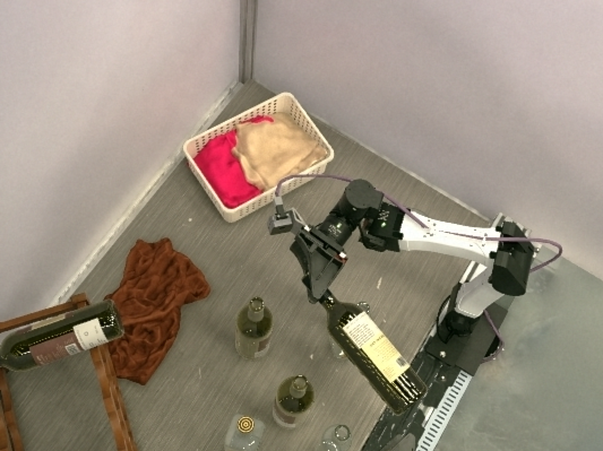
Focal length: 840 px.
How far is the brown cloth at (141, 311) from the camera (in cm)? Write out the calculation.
Actual size: about 26.6 cm
Opposite edges: (110, 356), (182, 253)
Size in the image = sqrt((182 - 110)^2 + (356 - 253)^2) = 126 px
Depth = focal length * actual size / size in the image = 840 * 26.6 / 126 = 177.3 cm
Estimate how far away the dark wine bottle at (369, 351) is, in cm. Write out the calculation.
Actual size: about 24.5 cm
Opposite edges: (323, 295), (413, 404)
Size in the image = sqrt((413 - 323)^2 + (404 - 295)^2) = 141 px
Depth = focal length * actual size / size in the image = 840 * 24.5 / 141 = 146.0 cm
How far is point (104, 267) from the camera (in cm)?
184.7
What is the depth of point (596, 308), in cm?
197.9
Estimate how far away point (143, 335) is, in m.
1.771
